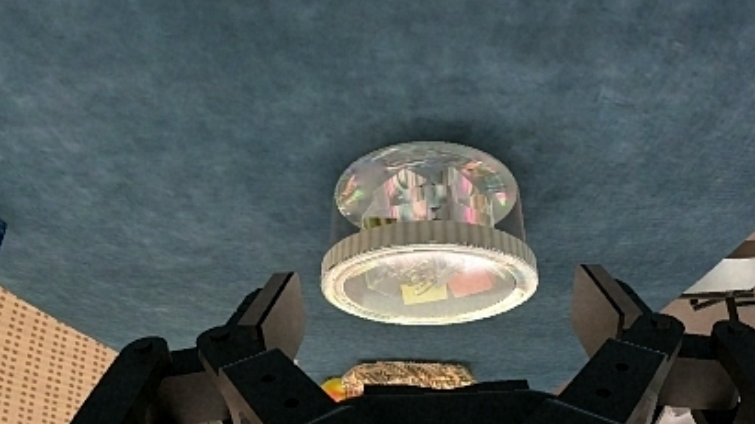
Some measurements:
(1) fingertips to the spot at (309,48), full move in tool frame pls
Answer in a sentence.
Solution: Shift 46 mm left, 78 mm up and 42 mm forward.
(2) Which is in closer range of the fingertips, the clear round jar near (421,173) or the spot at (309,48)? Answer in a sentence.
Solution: It's the clear round jar near (421,173).
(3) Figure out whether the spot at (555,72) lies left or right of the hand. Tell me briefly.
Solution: right
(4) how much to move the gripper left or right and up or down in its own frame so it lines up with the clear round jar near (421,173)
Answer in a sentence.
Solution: It's 5 mm left and 24 mm up.
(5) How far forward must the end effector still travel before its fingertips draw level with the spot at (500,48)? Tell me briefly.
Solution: Roughly 44 mm.
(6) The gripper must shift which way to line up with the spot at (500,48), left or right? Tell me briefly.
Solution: Right, that's it.
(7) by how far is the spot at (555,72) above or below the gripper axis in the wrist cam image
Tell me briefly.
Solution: 69 mm up.
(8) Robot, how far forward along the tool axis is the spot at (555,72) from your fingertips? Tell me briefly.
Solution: Estimated 52 mm.
